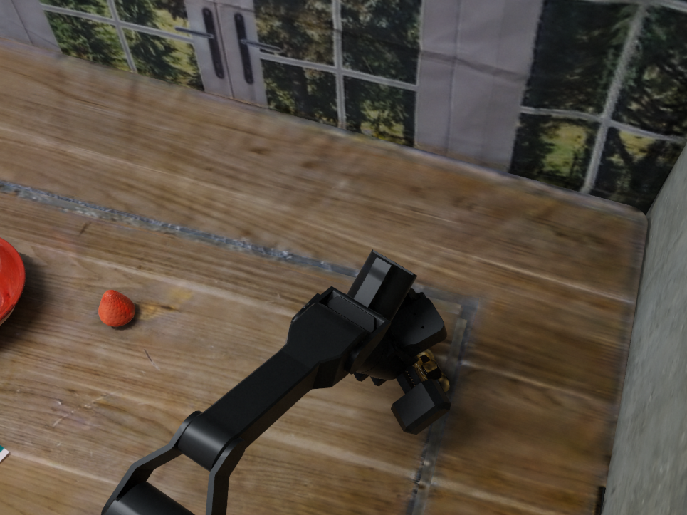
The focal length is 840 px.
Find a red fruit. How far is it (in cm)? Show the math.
Position in the image: (113, 301)
Edge pixels: (100, 303), (133, 316)
Size in the image = √((133 - 100)² + (316 - 303)²) = 35 px
True size ≈ 4.4 cm
Depth = focal length × true size / size in the image = 840 × 4.4 / 35 = 105.6 cm
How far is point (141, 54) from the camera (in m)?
1.28
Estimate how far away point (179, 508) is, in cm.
69.6
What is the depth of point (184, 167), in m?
1.23
